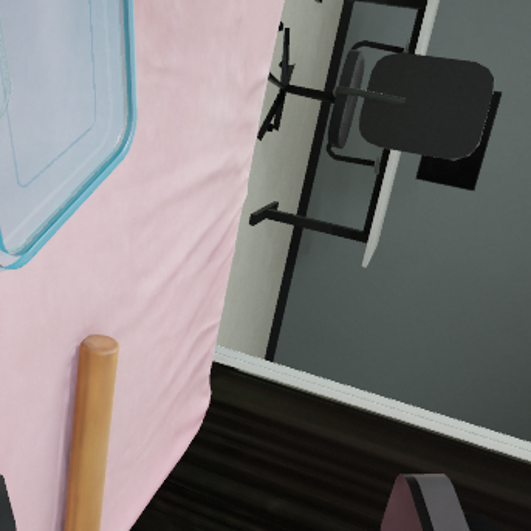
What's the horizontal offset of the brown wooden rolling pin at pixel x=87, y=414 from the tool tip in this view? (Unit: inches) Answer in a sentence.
Seen from the wrist camera, the brown wooden rolling pin at pixel x=87, y=414 is offset from the fingertips by 2.6 in left.
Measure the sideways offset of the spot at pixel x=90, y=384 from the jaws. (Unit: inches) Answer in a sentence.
Laterally, the spot at pixel x=90, y=384 lies away from the gripper tips by 2.5 in left.
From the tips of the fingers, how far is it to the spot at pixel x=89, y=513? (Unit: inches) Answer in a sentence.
Measured at the fingertips, my distance to the spot at pixel x=89, y=513 is 17.2 in.
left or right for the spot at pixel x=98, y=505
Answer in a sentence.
For alignment with the spot at pixel x=98, y=505, the direction of travel is left.
